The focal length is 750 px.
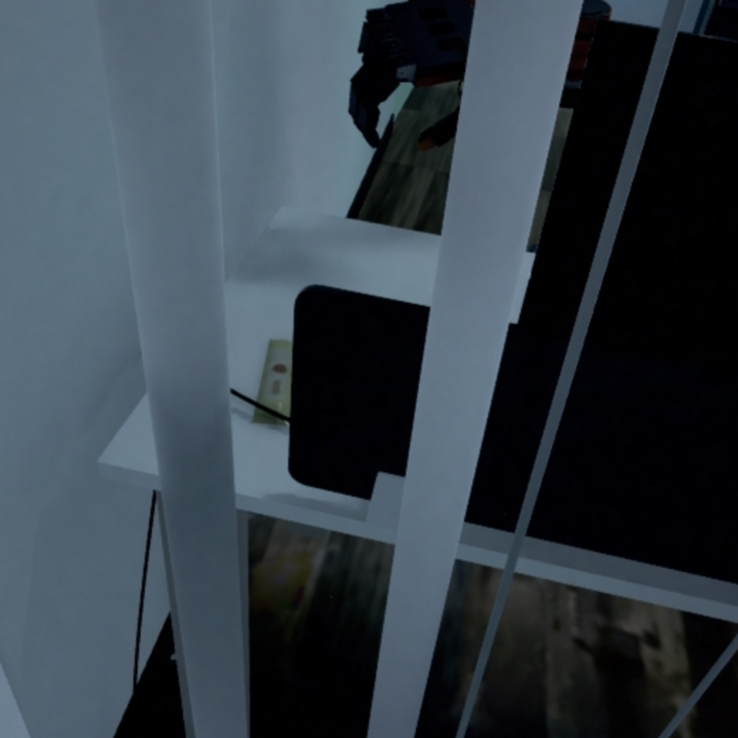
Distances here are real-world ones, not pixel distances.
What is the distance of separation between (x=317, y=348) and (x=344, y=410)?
0.241 ft

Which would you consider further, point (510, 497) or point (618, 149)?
point (510, 497)

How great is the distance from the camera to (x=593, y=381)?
621 millimetres

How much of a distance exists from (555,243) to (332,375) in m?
0.23

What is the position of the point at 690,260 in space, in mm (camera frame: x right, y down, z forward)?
(274, -93, 635)

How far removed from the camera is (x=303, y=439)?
0.74 metres

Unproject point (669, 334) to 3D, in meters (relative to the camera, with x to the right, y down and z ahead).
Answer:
(0.265, -0.031, 0.659)

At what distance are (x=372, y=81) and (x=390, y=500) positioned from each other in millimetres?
549

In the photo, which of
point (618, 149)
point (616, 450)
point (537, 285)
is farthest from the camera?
point (537, 285)

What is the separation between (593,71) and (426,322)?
0.24 m

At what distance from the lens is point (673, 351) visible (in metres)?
0.67

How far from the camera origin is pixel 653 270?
2.088ft

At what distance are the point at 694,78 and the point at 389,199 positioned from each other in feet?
7.90

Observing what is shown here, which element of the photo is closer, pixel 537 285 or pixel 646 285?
pixel 646 285

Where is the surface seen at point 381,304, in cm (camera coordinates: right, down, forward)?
(1.0, -5.3, 61.8)

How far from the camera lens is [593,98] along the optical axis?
1.939 feet

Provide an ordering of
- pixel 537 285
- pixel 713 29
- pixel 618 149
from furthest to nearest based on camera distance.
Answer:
pixel 713 29 > pixel 537 285 > pixel 618 149

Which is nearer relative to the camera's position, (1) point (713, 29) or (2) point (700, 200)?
(2) point (700, 200)

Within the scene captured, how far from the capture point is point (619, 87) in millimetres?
581

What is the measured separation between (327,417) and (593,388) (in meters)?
0.24

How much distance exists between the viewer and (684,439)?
0.64 metres

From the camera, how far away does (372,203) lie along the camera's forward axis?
9.463ft

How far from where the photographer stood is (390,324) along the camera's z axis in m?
0.63
